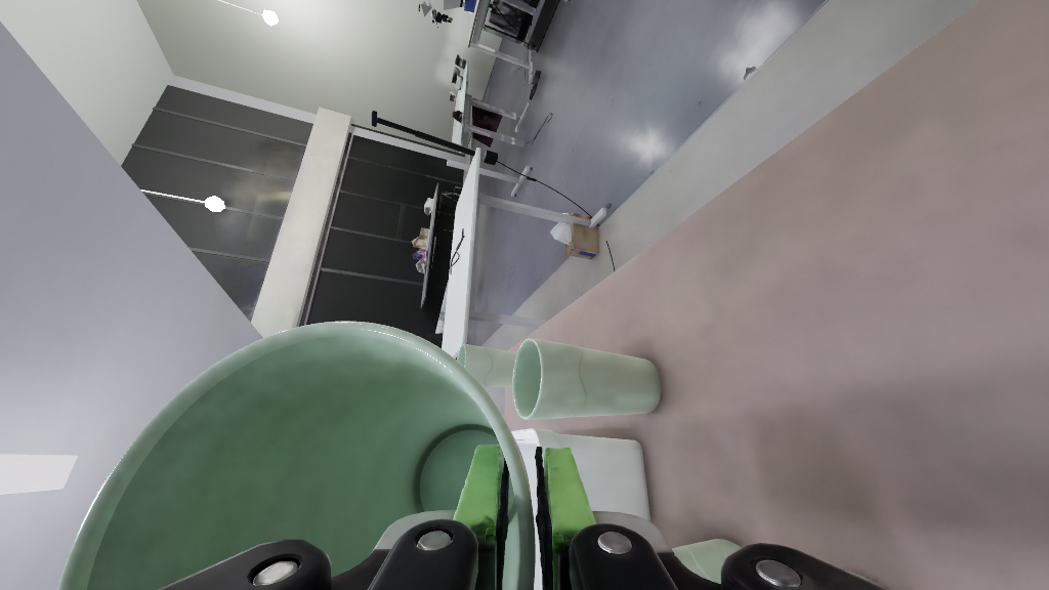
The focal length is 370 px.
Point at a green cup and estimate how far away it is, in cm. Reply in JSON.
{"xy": [620, 379], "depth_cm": 41.0}
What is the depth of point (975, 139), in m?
0.220
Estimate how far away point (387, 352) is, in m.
0.096
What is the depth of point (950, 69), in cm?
23.5
